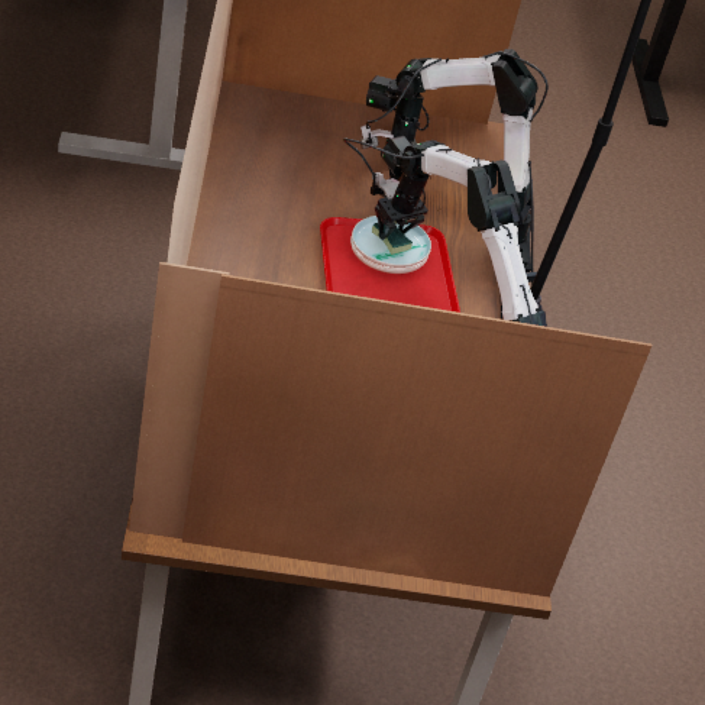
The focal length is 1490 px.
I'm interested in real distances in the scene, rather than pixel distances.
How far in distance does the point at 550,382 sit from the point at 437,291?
100.0 centimetres

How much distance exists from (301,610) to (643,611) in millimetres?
880

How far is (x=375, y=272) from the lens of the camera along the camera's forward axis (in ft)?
11.228

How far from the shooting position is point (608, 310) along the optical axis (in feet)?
15.450

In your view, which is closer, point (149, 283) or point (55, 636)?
point (55, 636)

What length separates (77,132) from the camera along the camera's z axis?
16.182ft

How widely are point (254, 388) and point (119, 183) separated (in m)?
2.439

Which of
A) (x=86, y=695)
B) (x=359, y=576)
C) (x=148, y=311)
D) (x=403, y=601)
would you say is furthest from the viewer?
(x=148, y=311)

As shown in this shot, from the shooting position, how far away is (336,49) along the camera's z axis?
151.98 inches

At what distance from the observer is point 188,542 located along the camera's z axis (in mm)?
2728

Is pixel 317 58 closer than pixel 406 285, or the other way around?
pixel 406 285

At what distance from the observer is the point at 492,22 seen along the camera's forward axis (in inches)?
149.50

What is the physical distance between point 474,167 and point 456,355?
77.4 cm

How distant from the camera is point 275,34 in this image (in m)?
3.835

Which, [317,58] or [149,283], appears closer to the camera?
[317,58]

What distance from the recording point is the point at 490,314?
338.7 centimetres

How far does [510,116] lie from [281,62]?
0.800 meters

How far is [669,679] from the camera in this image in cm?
364.4

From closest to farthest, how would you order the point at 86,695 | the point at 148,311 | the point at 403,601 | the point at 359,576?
the point at 359,576 → the point at 86,695 → the point at 403,601 → the point at 148,311

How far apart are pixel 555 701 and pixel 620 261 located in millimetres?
1828

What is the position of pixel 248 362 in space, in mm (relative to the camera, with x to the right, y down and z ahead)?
(-170, 17, 2435)

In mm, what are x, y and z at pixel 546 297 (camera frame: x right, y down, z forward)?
(610, -173, 4703)

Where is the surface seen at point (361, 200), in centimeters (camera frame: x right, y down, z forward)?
(2.1, -37.0, 363.3)
